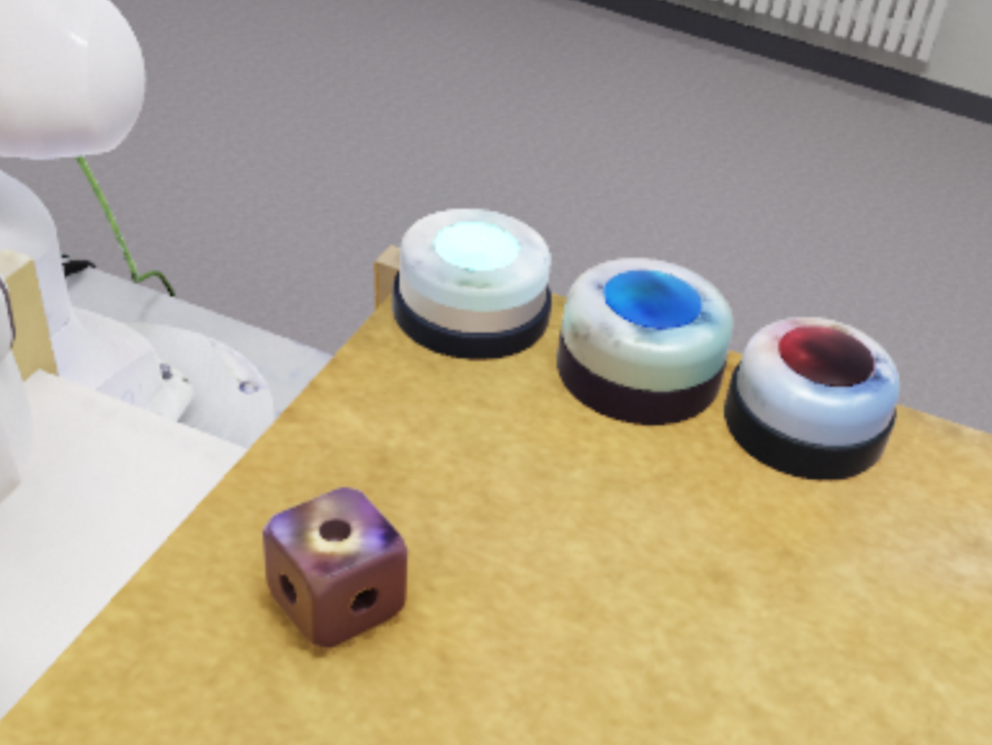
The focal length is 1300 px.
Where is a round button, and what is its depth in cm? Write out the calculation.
Position in the image: (830, 359)
Opposite edges: (781, 344), (873, 367)
Size in pixels = sqrt((873 - 781)^2 + (367 - 344)^2) = 95 px
True size: about 3.8 cm
Depth = focal length * true size / size in pixels = 1300 * 3.8 / 95 = 52.0 cm
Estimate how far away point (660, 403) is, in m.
0.527
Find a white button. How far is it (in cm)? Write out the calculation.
Position in the image: (493, 269)
Opposite edges: (392, 284), (548, 284)
Size in pixels = 548 - 392 = 156 px
True size: about 6.9 cm
Depth = focal length * true size / size in pixels = 1300 * 6.9 / 156 = 57.5 cm
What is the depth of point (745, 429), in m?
0.525
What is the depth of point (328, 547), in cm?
41.5
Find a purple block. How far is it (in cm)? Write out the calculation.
Position in the image: (336, 550)
Opposite edges: (304, 503), (368, 629)
Size in pixels = sqrt((368 - 304)^2 + (629 - 503)^2) = 141 px
True size: about 4.7 cm
Depth = focal length * true size / size in pixels = 1300 * 4.7 / 141 = 43.3 cm
